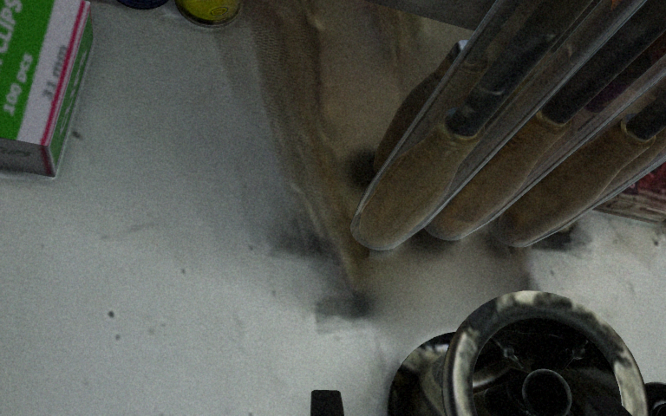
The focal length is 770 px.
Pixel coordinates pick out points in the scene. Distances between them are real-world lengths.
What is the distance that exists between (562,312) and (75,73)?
0.707ft

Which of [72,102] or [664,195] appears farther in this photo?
[664,195]

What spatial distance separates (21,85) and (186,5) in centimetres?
9.3

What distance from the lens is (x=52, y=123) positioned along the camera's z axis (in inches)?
11.69

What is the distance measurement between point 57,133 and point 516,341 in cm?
20.1

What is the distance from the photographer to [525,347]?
30.7cm

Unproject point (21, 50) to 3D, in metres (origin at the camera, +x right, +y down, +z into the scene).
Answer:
(-0.124, -0.063, 0.305)

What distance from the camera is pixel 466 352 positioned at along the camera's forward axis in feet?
0.866

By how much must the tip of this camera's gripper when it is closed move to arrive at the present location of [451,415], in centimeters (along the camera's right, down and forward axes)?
(0.6, 1.3, 5.9)

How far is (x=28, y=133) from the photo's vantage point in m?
0.293

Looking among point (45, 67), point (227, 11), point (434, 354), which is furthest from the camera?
point (227, 11)

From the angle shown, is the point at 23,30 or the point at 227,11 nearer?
the point at 23,30

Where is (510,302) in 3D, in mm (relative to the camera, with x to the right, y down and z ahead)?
(64, 34, 275)

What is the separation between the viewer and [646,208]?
369mm

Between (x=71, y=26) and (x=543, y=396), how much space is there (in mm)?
236

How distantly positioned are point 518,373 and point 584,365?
0.148ft

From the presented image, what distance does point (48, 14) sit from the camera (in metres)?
0.314

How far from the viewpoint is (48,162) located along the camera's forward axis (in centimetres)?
30.6

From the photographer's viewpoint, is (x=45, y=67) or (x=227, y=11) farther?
(x=227, y=11)

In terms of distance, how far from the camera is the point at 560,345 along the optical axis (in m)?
0.292

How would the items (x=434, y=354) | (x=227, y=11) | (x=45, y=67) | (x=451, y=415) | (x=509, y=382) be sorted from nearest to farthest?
(x=451, y=415), (x=509, y=382), (x=45, y=67), (x=434, y=354), (x=227, y=11)

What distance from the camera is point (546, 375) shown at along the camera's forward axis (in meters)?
0.271

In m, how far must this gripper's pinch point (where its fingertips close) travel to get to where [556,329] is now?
0.102

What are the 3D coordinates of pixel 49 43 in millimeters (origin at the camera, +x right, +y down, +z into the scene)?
(-114, -66, 309)

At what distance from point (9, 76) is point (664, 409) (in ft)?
0.924

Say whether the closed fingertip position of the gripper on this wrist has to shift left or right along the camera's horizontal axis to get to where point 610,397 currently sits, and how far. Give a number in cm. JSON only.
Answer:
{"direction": "right", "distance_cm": 3.8}
